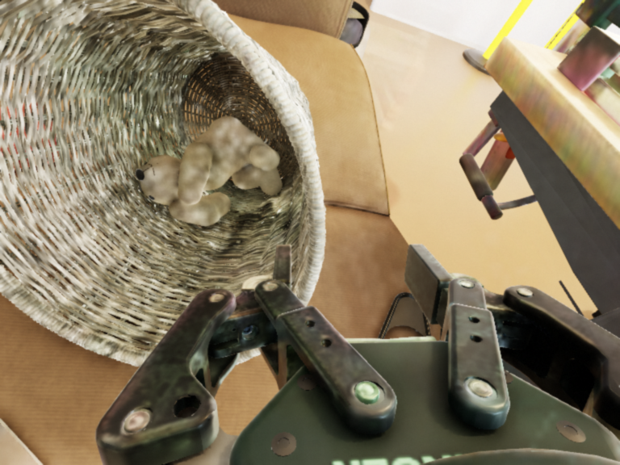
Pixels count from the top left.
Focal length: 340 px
[INFO] the stuffed toy at (164, 173) → the spot at pixel (231, 408) length: 0.242 m
[INFO] distance from camera to the spot at pixel (158, 7): 0.221 m
[INFO] the grey wicker basket at (117, 26) distance from lens: 0.260 m
[INFO] the stuffed toy at (164, 173) depth (from camera): 0.356 m
[INFO] front-most of the spot at pixel (67, 69), the spot at pixel (587, 393): the spot at pixel (587, 393)
[INFO] which farther the spot at pixel (614, 219) or the spot at pixel (360, 27): the spot at pixel (360, 27)
[INFO] estimated depth of the spot at pixel (369, 348): 0.096 m
